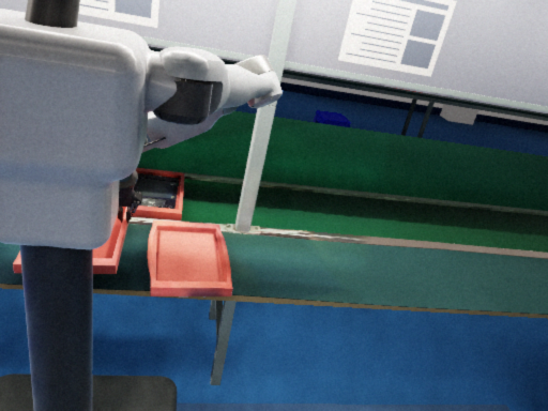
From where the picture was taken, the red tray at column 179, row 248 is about 1.33 m away.
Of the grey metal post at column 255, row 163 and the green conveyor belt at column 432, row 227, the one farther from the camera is the green conveyor belt.
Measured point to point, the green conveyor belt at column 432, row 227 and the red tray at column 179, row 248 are 1.06 m apart.
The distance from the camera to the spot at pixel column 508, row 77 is 1.39 m.
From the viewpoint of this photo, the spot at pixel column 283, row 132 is 2.56 m away.
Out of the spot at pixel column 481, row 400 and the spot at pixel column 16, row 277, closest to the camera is the spot at pixel column 16, row 277.
